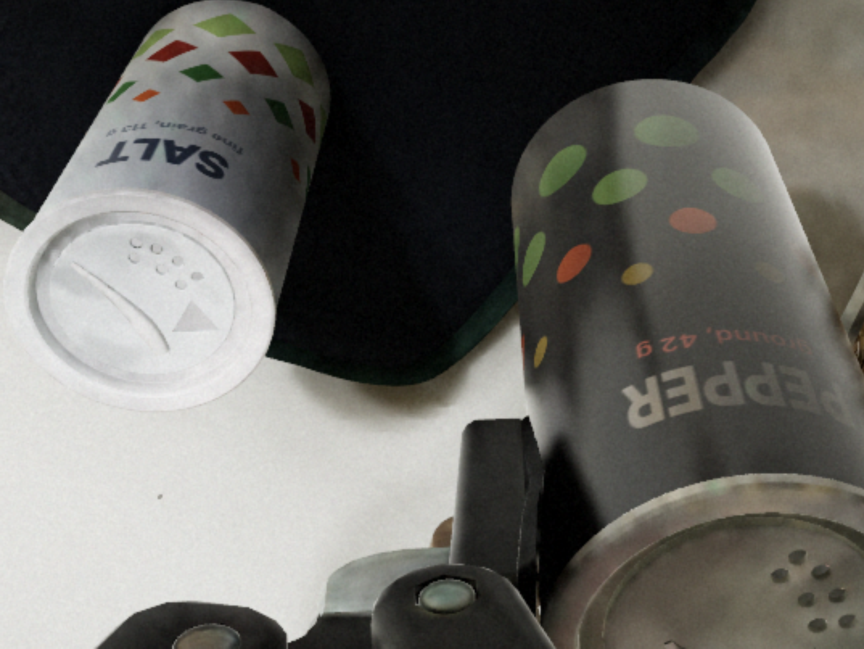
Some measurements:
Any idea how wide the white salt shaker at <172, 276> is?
Approx. 4 cm

